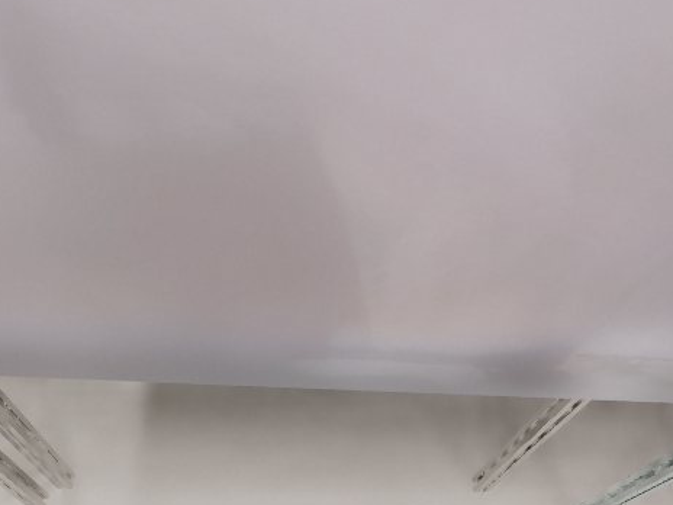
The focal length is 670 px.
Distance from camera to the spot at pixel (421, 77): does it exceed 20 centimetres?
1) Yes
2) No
1
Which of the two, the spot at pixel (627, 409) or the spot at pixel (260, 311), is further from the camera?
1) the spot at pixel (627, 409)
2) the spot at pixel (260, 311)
1
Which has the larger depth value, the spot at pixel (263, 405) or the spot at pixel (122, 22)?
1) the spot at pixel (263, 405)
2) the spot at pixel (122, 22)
1
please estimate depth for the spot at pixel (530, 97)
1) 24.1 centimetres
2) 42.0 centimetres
2
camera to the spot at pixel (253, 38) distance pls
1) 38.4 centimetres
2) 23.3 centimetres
1
